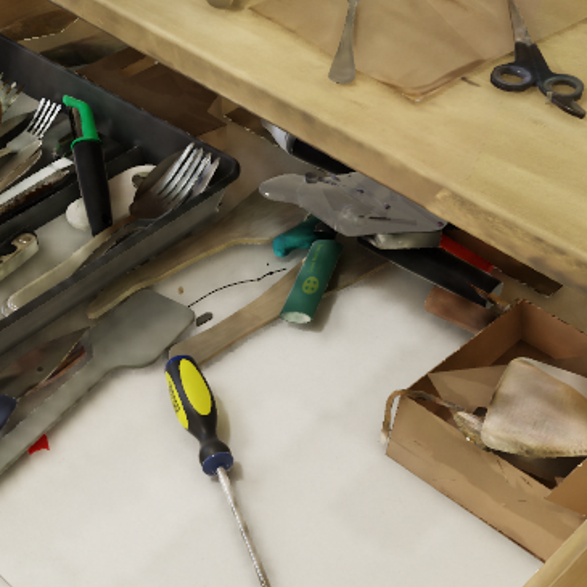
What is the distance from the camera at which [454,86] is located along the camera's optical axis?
0.848 meters

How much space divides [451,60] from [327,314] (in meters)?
0.214

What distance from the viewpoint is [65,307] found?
935 millimetres

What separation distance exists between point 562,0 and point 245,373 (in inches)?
14.43

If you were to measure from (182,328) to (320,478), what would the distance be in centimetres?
16.8

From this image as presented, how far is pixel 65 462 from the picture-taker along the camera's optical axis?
2.726 ft

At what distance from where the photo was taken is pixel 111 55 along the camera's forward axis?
1.171m

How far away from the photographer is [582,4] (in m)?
0.940

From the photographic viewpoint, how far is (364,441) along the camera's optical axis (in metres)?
0.859

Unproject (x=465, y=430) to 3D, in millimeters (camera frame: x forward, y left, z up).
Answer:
(807, -110, -88)

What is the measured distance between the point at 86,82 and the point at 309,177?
0.813 feet

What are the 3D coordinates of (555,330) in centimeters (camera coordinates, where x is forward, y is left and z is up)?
(90.9, -18.8, -2.7)

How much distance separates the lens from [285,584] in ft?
2.522

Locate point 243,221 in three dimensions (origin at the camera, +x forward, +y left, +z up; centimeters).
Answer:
(102.0, 4.1, 6.0)

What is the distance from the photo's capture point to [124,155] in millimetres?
1068

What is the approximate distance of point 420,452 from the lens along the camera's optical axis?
32.83 inches
